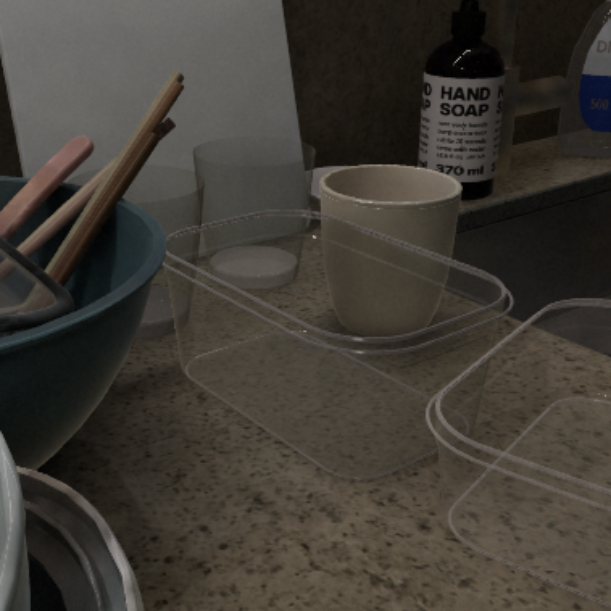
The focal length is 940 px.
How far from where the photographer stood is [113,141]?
68.9 cm

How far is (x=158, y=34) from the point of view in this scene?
705 mm

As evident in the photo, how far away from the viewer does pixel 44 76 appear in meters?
0.650

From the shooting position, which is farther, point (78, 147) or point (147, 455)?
point (78, 147)

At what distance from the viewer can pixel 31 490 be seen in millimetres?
285

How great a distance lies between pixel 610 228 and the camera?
105.0 centimetres

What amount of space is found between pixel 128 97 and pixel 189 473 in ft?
1.101

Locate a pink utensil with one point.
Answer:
(18,215)

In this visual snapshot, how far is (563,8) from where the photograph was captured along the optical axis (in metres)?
1.102

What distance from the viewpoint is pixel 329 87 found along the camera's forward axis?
35.76 inches

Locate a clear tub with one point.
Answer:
(590, 395)

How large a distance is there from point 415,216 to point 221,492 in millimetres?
215

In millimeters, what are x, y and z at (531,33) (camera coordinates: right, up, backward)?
(254, 308, -1078)

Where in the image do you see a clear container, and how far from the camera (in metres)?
(357, 363), 0.432 metres

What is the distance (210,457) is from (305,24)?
51.0 centimetres

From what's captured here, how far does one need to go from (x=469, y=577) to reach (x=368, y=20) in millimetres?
640

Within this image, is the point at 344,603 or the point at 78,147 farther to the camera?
the point at 78,147

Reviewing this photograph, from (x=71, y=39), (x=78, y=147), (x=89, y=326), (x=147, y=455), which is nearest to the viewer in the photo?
(x=89, y=326)

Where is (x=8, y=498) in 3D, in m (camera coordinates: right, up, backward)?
(-0.066, -0.043, -0.207)

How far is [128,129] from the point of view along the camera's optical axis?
696 millimetres
